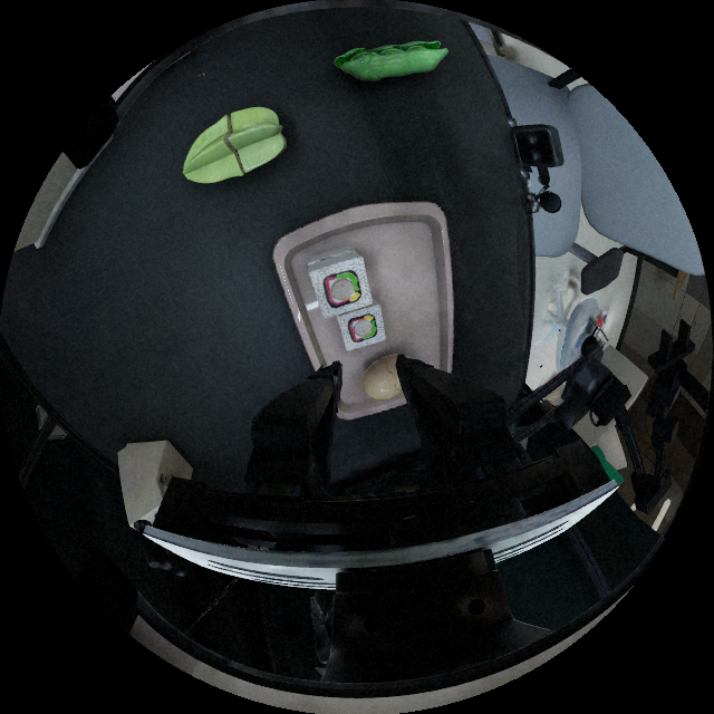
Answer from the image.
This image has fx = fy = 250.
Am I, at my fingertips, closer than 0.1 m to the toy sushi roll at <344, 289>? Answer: Yep.
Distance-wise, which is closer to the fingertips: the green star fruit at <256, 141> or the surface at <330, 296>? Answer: The surface at <330, 296>.
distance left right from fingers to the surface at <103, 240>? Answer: 0.234 m left.
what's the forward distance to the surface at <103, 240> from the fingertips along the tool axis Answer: 0.044 m.
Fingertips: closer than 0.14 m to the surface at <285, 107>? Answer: Nope.
